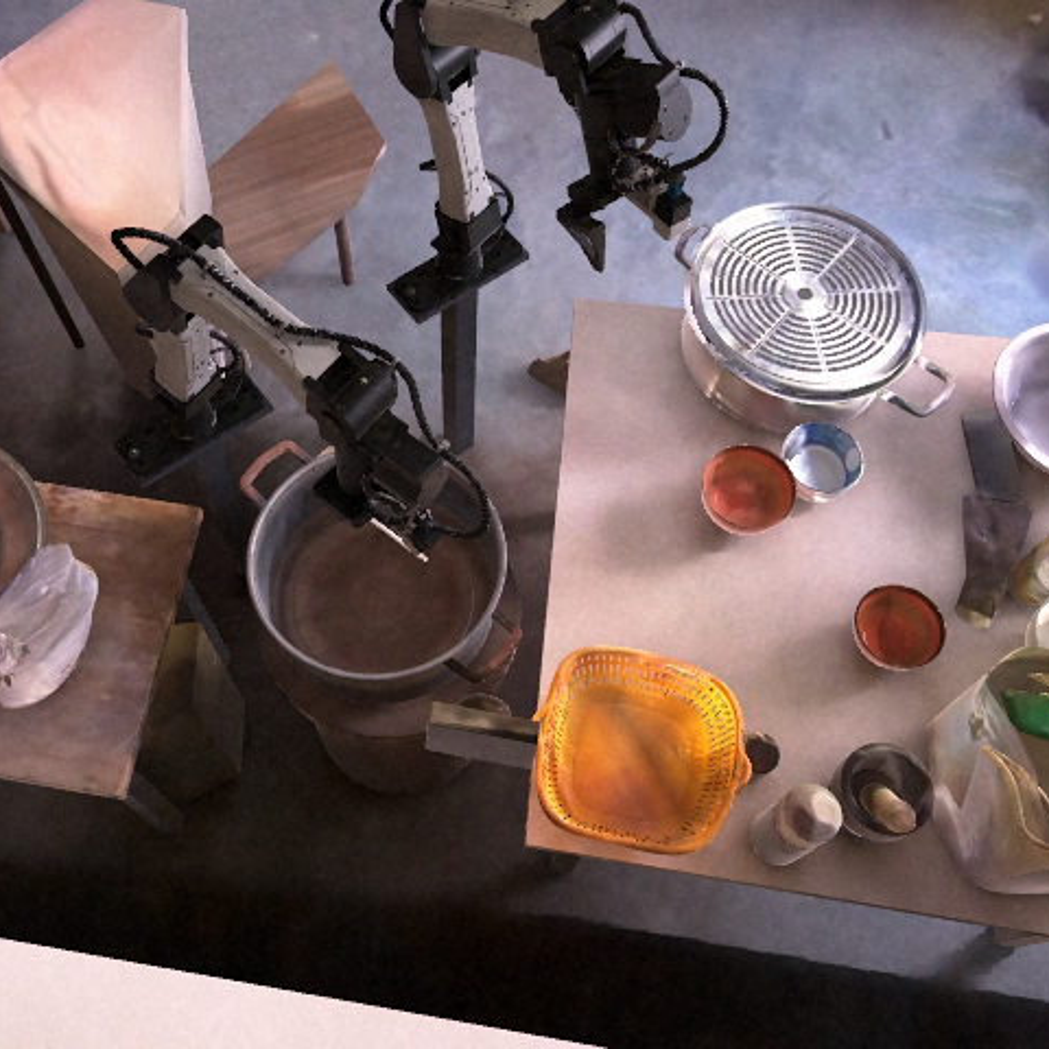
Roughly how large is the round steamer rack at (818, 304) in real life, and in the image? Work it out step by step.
Physical size ≈ 29.6 cm
Edge pixels: (699, 297), (911, 297)
Size in pixels = 911 − 699 = 212 px
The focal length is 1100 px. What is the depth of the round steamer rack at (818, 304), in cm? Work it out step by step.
Depth = focal length × physical size ÷ size in pixels = 1100 × 29.6 ÷ 212 = 153.6 cm
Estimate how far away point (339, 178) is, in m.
2.08
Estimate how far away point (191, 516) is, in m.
1.45
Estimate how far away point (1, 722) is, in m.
1.35
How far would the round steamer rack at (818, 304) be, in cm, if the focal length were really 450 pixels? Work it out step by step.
Depth = focal length × physical size ÷ size in pixels = 450 × 29.6 ÷ 212 = 62.8 cm
